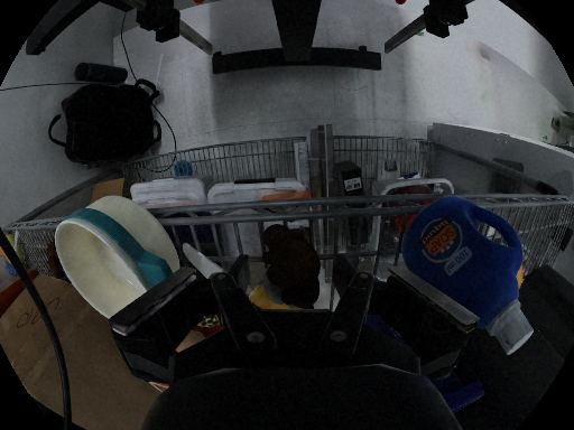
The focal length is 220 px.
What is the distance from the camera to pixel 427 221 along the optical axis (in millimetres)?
133

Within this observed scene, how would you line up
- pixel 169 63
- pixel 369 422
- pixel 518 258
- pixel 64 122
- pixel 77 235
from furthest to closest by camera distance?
1. pixel 169 63
2. pixel 64 122
3. pixel 77 235
4. pixel 518 258
5. pixel 369 422

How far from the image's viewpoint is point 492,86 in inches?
24.17

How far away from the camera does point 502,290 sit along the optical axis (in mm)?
66

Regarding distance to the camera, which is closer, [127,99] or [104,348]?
[104,348]

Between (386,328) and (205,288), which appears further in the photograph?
(386,328)

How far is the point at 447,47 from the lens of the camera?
1.902 ft

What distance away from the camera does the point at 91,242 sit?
168mm

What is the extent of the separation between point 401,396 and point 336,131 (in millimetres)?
886

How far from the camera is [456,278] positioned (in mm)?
95

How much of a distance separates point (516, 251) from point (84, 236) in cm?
35.4

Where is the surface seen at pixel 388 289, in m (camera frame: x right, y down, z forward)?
(0.054, 0.040, 0.102)

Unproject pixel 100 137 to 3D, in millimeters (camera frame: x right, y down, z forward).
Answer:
(-659, -275, 528)

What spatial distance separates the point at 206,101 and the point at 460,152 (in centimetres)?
96.6

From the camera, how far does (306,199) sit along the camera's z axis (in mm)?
178

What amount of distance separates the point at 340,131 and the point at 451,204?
76.5cm

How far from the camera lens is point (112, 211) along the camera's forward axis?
129 mm

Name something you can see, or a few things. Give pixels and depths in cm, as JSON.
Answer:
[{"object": "blue detergent bottle", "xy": [441, 236], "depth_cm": 11.7}, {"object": "brown animal plush toy", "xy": [287, 287], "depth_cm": 13.0}]
